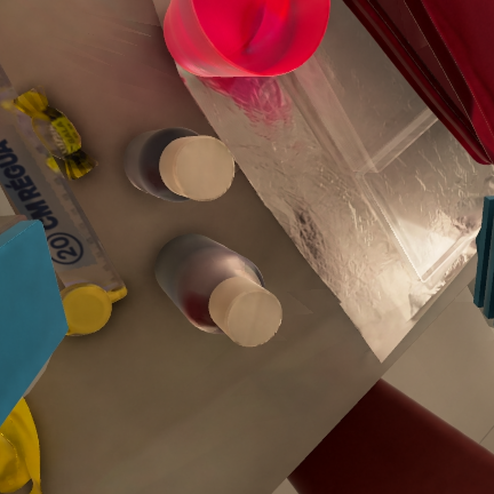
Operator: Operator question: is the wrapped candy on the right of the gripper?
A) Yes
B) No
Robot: B) No
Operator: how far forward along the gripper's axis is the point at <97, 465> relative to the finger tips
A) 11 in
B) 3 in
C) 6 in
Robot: C) 6 in
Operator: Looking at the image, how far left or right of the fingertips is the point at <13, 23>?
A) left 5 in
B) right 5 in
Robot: A) left 5 in
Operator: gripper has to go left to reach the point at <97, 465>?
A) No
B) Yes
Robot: B) Yes
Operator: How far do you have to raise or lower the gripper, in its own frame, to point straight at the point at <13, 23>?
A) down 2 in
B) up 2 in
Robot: B) up 2 in
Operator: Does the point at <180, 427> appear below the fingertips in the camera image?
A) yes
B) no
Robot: A) yes
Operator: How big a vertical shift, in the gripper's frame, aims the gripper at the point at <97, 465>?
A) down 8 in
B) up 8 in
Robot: A) down 8 in
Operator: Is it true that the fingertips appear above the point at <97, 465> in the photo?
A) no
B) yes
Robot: B) yes
